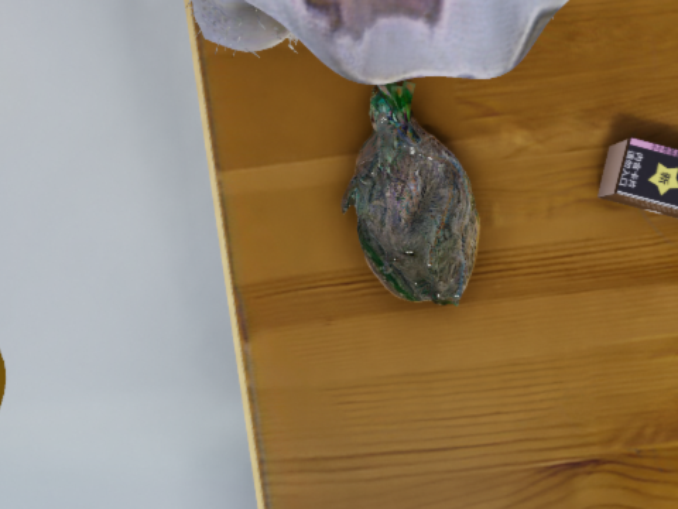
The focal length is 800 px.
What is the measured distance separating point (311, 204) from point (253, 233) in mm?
26

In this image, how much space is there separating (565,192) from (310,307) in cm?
11.5

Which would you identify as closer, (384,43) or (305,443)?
(384,43)

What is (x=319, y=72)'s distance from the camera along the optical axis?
0.321 metres

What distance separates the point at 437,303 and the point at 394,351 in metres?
0.030

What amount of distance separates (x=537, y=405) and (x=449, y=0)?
184mm

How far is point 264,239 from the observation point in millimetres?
326

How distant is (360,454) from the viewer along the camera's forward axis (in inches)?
13.01

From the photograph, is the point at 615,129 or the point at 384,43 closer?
the point at 384,43

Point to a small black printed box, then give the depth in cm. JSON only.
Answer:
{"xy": [670, 178], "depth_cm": 30.0}

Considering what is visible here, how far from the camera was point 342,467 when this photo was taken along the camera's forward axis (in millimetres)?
331

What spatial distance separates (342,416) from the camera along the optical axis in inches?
12.98

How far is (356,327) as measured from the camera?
0.327 metres

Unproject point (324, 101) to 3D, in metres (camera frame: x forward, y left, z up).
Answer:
(0.322, 0.006, 0.062)

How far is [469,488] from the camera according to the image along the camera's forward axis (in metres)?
0.331

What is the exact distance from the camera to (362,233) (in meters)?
0.309

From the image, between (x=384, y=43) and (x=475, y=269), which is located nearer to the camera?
(x=384, y=43)

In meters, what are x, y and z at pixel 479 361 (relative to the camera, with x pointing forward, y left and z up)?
(0.328, -0.058, -0.044)
